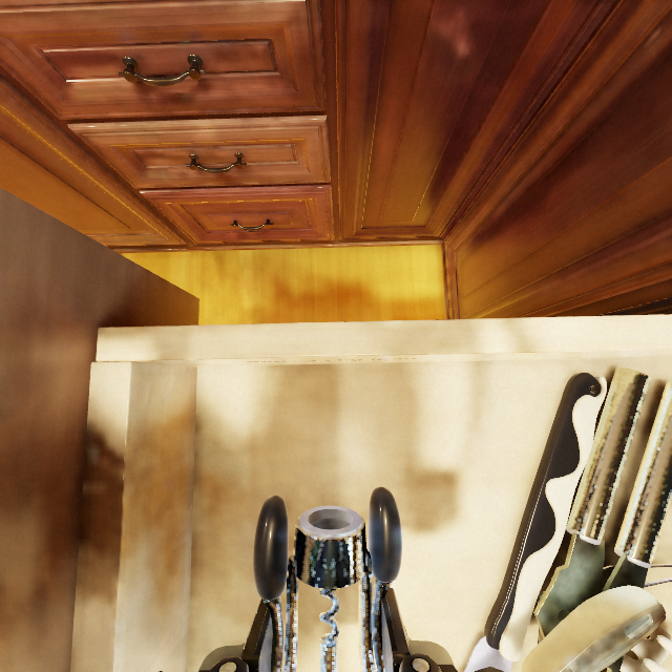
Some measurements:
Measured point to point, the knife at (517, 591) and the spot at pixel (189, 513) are 191 mm apart.
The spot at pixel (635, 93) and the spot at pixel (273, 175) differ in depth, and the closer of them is the spot at pixel (635, 93).
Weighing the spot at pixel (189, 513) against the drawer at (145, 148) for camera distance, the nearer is the spot at pixel (189, 513).
